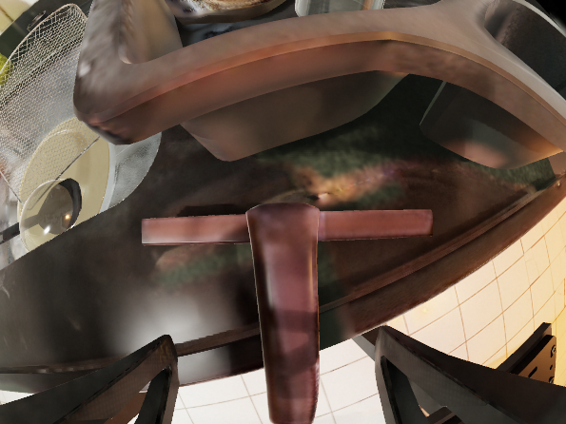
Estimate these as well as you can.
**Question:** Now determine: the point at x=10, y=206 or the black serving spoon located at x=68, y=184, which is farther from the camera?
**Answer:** point at x=10, y=206

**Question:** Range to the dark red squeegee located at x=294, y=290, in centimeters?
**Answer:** 10.1

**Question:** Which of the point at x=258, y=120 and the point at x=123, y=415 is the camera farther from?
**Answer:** point at x=123, y=415

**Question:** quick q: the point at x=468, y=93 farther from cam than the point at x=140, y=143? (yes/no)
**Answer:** no

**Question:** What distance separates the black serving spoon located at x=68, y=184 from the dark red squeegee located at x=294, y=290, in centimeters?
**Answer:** 29.0

